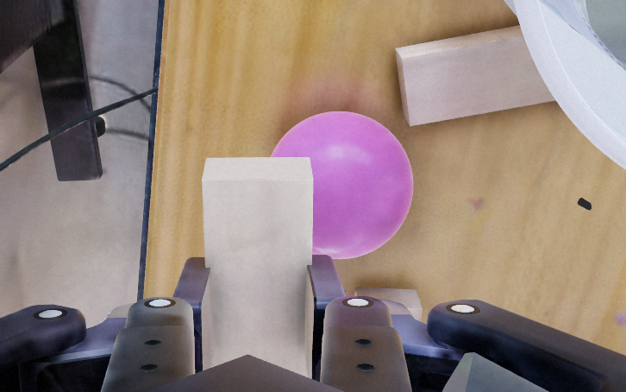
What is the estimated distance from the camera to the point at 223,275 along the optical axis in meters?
0.17

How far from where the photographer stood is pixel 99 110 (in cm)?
60.4

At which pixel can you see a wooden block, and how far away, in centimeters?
(462,62), 26.0 centimeters

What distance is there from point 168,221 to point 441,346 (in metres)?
0.18

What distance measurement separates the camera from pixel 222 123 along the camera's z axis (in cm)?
27.9

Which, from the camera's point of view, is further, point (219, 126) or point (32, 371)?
point (219, 126)

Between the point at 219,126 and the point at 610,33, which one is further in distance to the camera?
the point at 219,126

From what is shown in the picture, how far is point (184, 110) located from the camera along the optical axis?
0.28 meters

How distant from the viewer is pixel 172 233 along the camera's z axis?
0.971ft

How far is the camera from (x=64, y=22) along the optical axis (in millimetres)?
1078

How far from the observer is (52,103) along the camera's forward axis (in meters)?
1.12

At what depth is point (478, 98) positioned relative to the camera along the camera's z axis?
10.44 inches

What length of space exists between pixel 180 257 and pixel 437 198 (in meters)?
0.10

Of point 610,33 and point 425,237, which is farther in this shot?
point 425,237

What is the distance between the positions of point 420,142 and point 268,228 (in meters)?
0.13

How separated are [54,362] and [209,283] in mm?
45

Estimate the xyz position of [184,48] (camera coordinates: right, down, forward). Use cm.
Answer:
(-4.5, -5.1, 26.8)

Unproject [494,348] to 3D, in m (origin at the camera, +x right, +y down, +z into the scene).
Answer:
(0.029, 0.025, 0.128)
